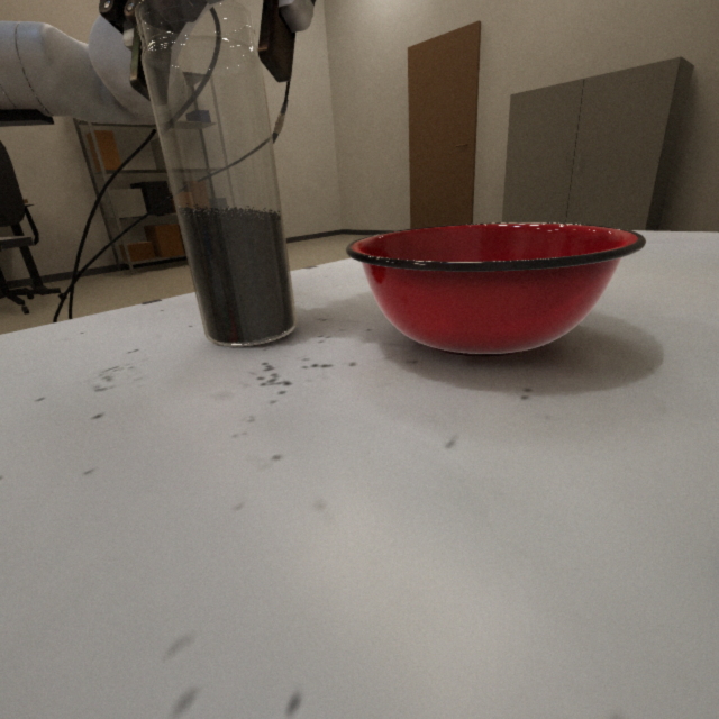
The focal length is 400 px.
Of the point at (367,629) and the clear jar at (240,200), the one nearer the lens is the point at (367,629).
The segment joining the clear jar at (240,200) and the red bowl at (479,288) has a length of 144 millimeters.
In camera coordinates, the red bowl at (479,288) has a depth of 175 millimeters.
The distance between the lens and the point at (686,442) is 141 millimeters.
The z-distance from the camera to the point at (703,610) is 88 millimeters.
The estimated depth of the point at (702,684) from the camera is 75 millimeters.
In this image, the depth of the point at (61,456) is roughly 159 millimeters.
